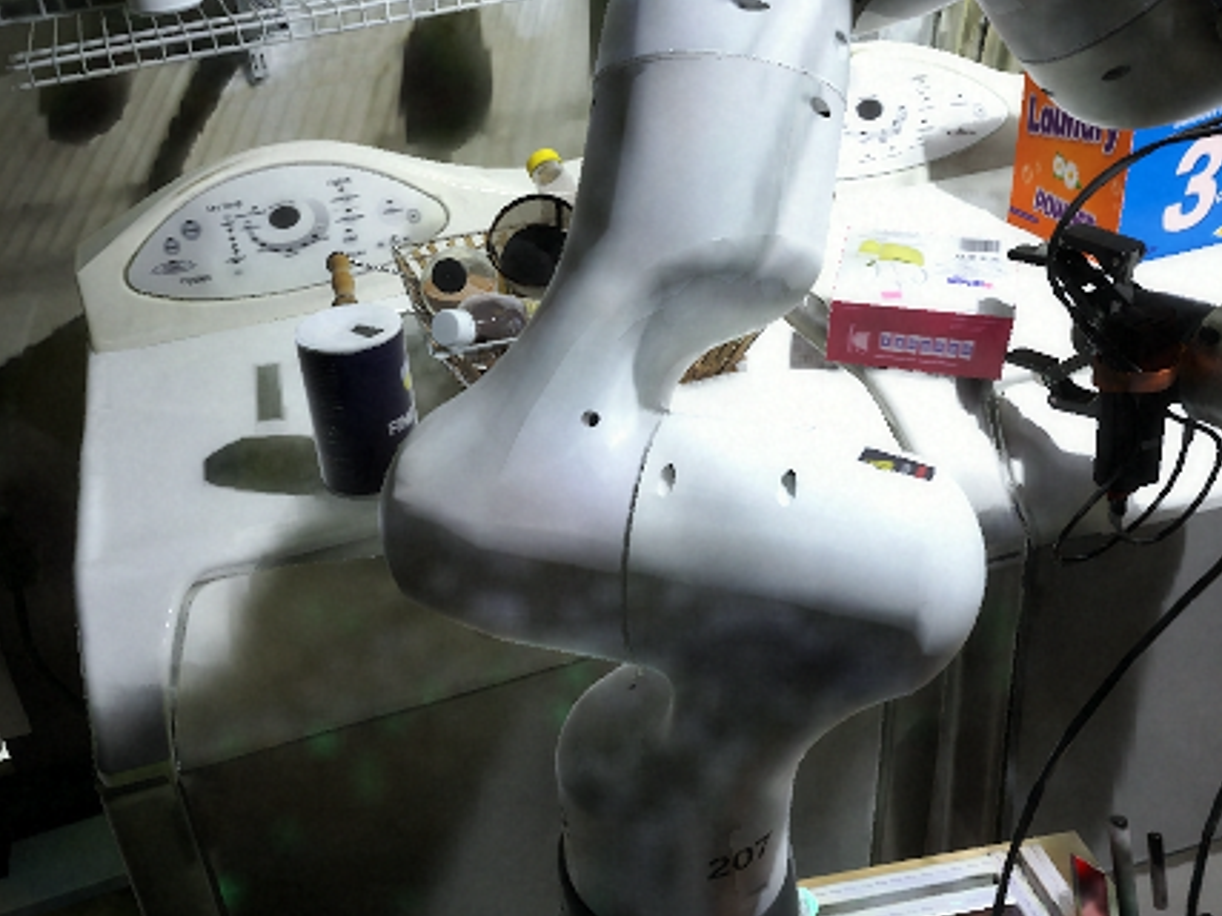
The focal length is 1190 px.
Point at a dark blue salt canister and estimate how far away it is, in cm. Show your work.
Pixel: (373, 362)
Opposite edges: (345, 306), (374, 500)
Size in the image = √((374 − 345)² + (500 − 306)²) = 196 px
True size ≈ 15.7 cm
Depth = focal length × true size / size in the image = 1190 × 15.7 / 196 = 95.3 cm
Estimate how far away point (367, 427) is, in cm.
92.8
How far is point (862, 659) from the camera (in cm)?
44.0
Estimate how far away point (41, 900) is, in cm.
173.6
